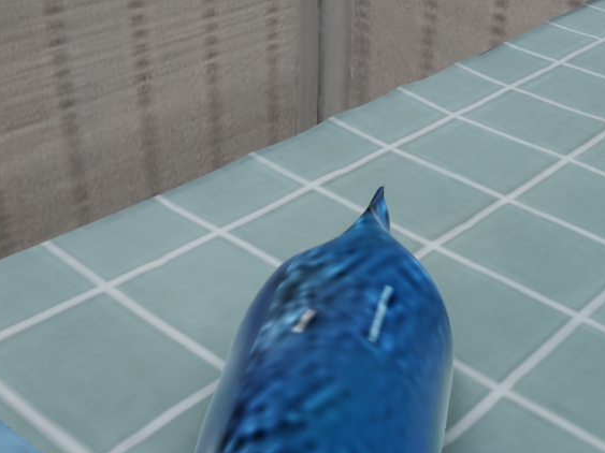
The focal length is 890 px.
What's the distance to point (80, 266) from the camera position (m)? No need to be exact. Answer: 0.23 m
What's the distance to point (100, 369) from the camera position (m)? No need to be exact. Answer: 0.20 m
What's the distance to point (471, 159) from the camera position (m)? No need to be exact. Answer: 0.30 m
